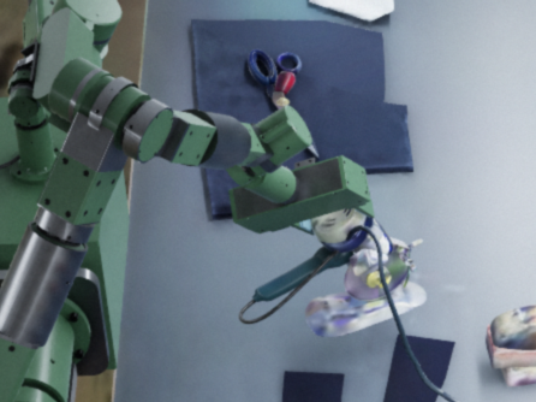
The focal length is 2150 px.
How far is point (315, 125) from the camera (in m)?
3.223
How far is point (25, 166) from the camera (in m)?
2.468
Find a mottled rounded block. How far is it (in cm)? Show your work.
Location: (526, 332)
Opposite edges: (525, 305), (525, 350)
Span in the image = 350 − 305 = 45 px
Real span ≈ 5.9 cm
Depth = focal length × real span / span in the image = 2150 × 5.9 / 45 = 281.9 cm
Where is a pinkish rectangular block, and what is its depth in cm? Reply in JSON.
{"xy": [496, 355], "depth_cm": 278.5}
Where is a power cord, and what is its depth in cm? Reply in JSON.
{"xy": [447, 397], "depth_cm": 270.9}
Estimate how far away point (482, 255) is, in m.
3.009
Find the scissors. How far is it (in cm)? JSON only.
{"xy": [275, 92], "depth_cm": 326.7}
